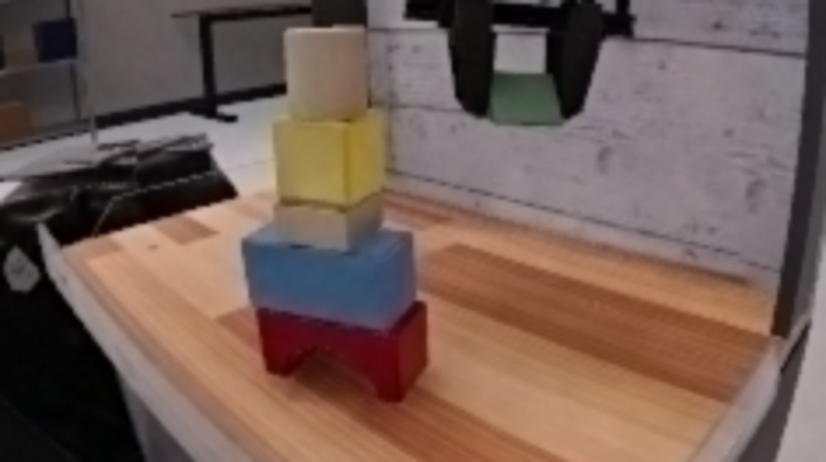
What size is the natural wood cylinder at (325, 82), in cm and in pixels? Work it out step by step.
Actual size ≈ 3.0 cm
Endpoints: (325, 28), (325, 121)
Size in pixels = 121 − 28 = 93 px
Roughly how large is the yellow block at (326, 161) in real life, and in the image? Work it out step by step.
Actual size ≈ 3.8 cm
Endpoints: (277, 165), (384, 157)
Size in pixels = √((384 − 277)² + (165 − 157)²) = 107 px
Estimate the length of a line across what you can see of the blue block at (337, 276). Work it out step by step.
Actual size ≈ 6.4 cm
Endpoints: (245, 271), (416, 281)
Size in pixels = √((416 − 245)² + (281 − 271)²) = 171 px
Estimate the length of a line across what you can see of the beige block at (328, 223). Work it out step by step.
Actual size ≈ 3.9 cm
Endpoints: (276, 229), (384, 218)
Size in pixels = √((384 − 276)² + (229 − 218)²) = 109 px
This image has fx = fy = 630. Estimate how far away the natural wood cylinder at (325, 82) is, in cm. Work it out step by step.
Depth = focal length × actual size / size in pixels = 630 × 3.0 / 93 = 20.3 cm
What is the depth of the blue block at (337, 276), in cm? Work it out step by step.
Depth = focal length × actual size / size in pixels = 630 × 6.4 / 171 = 23.6 cm
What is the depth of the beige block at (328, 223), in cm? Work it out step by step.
Depth = focal length × actual size / size in pixels = 630 × 3.9 / 109 = 22.5 cm
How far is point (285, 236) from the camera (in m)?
0.215
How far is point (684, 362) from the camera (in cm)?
24.4
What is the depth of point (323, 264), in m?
0.212
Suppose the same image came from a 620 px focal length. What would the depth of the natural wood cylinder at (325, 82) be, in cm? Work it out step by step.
Depth = focal length × actual size / size in pixels = 620 × 3.0 / 93 = 20.0 cm
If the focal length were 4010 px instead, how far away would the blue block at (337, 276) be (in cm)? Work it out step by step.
Depth = focal length × actual size / size in pixels = 4010 × 6.4 / 171 = 150.1 cm
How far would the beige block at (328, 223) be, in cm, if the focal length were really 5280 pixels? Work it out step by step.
Depth = focal length × actual size / size in pixels = 5280 × 3.9 / 109 = 188.9 cm
